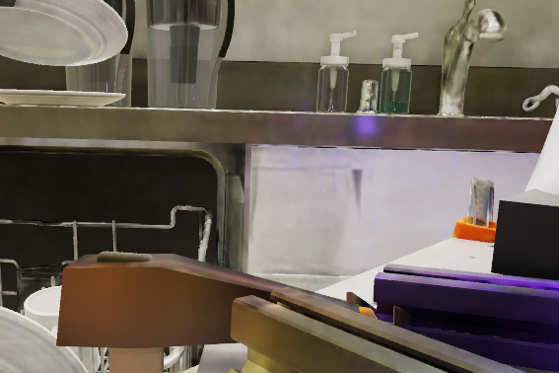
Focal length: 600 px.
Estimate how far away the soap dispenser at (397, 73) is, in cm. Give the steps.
Physical size ≈ 16.2 cm
Edges: (392, 113), (402, 35)
Size in the image = √((402 − 392)² + (113 − 35)²) = 79 px
Depth = focal length × physical size / size in the image = 600 × 16.2 / 79 = 123.0 cm
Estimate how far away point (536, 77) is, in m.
1.331
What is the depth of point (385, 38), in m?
1.324
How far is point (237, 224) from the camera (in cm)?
80.2
